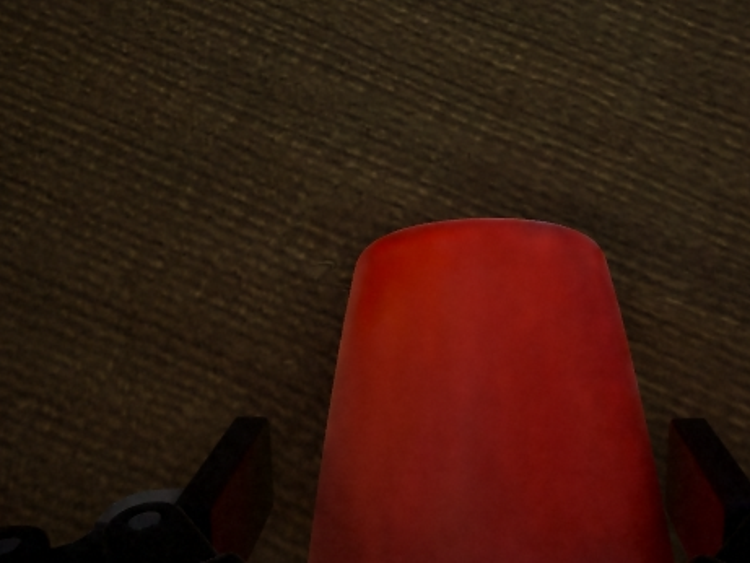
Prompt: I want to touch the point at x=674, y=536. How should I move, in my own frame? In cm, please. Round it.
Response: right 5, then down 3, then forward 1

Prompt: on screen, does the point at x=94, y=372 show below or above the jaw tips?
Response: above

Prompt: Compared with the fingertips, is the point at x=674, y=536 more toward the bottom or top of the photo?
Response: bottom

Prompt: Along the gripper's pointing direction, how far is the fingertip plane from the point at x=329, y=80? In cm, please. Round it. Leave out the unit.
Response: 5

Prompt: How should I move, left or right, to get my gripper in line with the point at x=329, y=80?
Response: left

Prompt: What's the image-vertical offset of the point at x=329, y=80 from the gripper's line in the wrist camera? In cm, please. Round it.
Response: up 8

